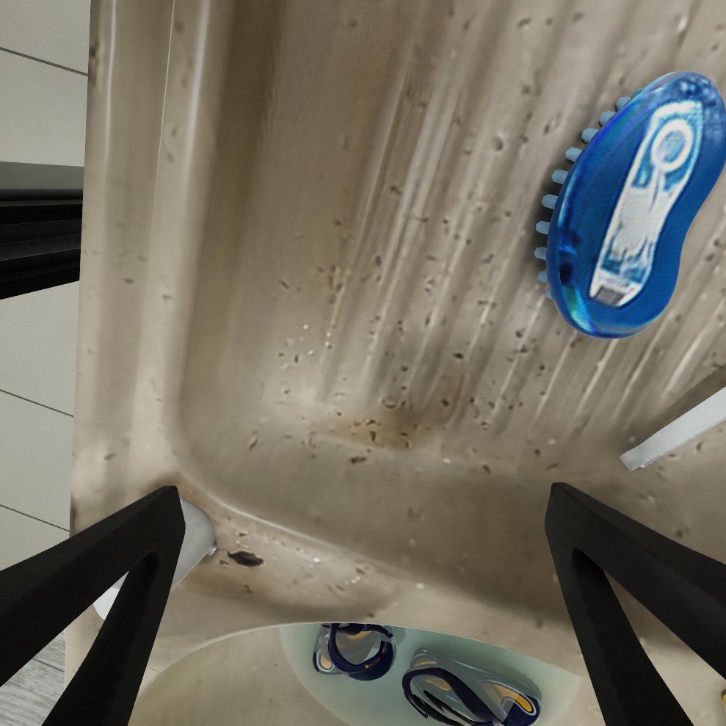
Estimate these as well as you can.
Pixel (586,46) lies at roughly 7.9in from the camera.
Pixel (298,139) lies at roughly 8.4in from the camera.
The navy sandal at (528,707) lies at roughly 18.1in from the camera.
